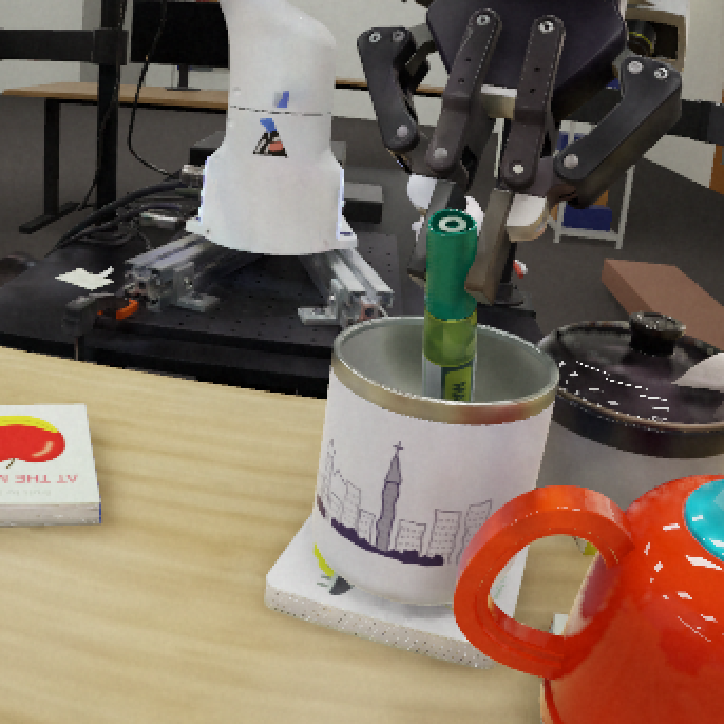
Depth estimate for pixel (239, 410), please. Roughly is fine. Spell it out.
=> forty-six centimetres
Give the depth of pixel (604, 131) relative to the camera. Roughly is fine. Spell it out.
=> twenty-four centimetres
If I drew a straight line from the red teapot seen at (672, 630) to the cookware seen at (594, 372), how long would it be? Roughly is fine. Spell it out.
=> eighteen centimetres
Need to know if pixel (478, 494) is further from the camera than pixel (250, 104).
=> no
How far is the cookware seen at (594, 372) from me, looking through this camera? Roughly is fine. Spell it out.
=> thirty-five centimetres
